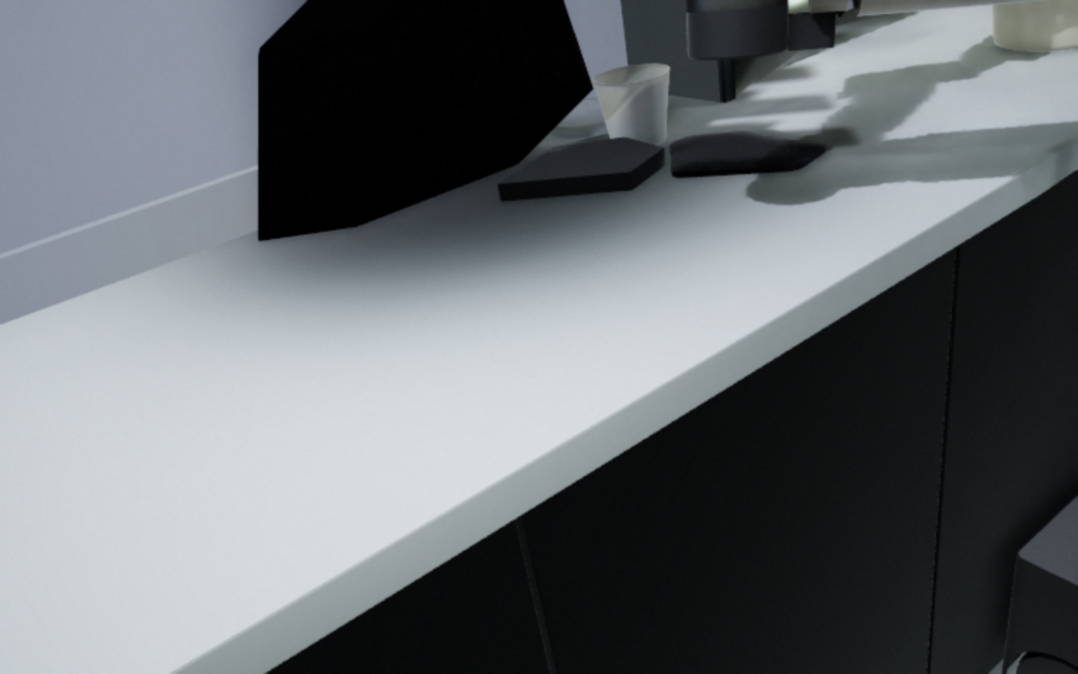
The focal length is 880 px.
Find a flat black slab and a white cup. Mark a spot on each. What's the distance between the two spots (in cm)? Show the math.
Flat black slab: pixel (739, 146), depth ≈ 94.3 cm
White cup: pixel (632, 106), depth ≈ 98.1 cm
Gap in the image plane ≈ 12.2 cm
Depth gap = 98.1 - 94.3 = 3.8 cm
Distance = sqrt(gap in the image plane^2 + depth gap^2) = sqrt(12.2^2 + 3.8^2) = 12.8 cm
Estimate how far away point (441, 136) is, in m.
0.972
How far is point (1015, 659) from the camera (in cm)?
129.7
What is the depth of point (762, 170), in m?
0.884
